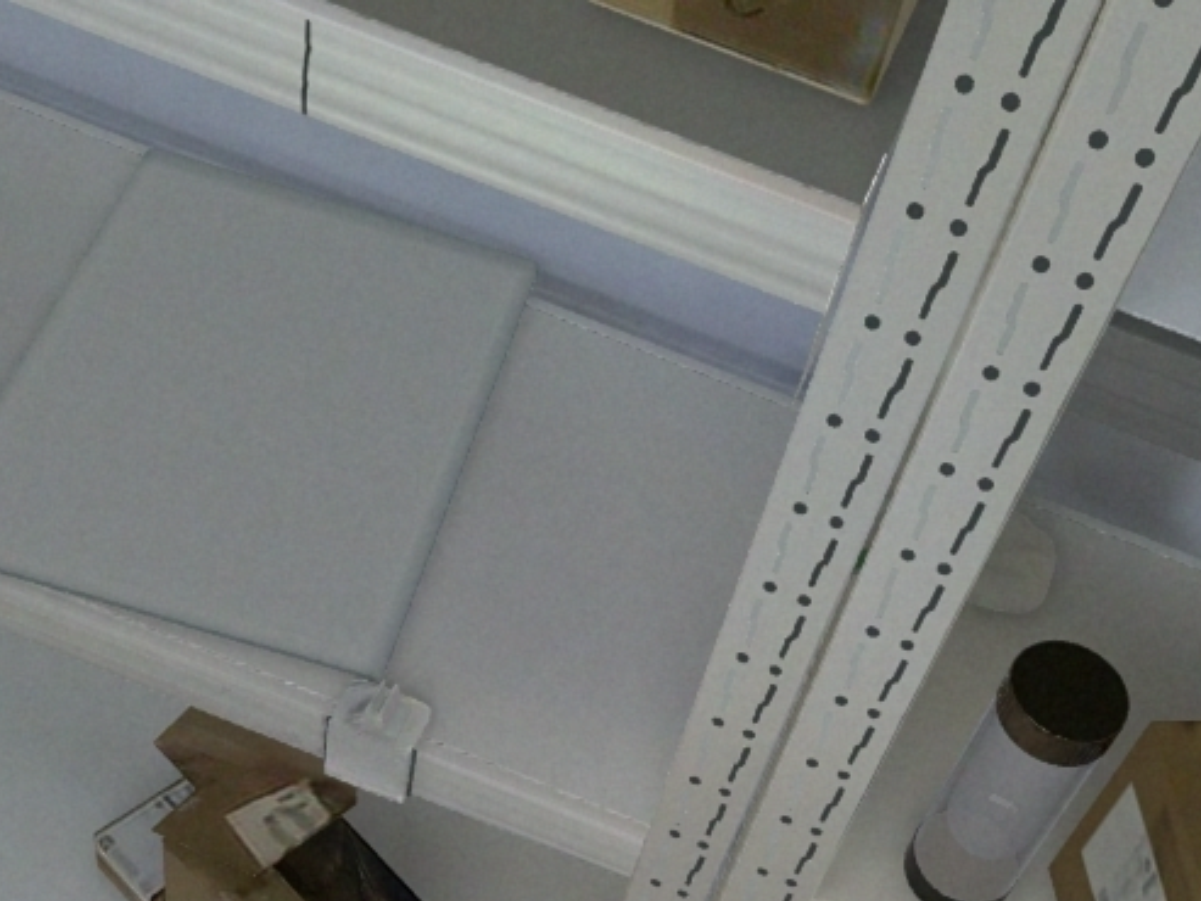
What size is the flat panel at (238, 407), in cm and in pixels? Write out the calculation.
Actual size ≈ 29.6 cm
Edges: (27, 345), (460, 474)
Size in pixels = √((460 − 27)² + (474 − 345)²) = 452 px
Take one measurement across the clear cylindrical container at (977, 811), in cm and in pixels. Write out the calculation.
Actual size ≈ 6.4 cm
Edges: (940, 790), (1038, 847)
Size in pixels = √((1038 − 940)² + (847 − 790)²) = 113 px
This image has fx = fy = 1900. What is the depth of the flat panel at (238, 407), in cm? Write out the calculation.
Distance from the camera = focal length × actual size ÷ size in pixels = 1900 × 29.6 ÷ 452 = 124.4 cm
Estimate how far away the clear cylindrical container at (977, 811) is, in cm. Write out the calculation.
Distance from the camera = focal length × actual size ÷ size in pixels = 1900 × 6.4 ÷ 113 = 107.6 cm
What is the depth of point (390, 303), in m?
1.34
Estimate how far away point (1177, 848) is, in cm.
101.9
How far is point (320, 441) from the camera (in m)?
1.26
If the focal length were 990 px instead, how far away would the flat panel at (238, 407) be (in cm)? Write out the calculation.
Distance from the camera = focal length × actual size ÷ size in pixels = 990 × 29.6 ÷ 452 = 64.8 cm
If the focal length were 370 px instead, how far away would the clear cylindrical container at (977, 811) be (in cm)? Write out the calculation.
Distance from the camera = focal length × actual size ÷ size in pixels = 370 × 6.4 ÷ 113 = 21.0 cm
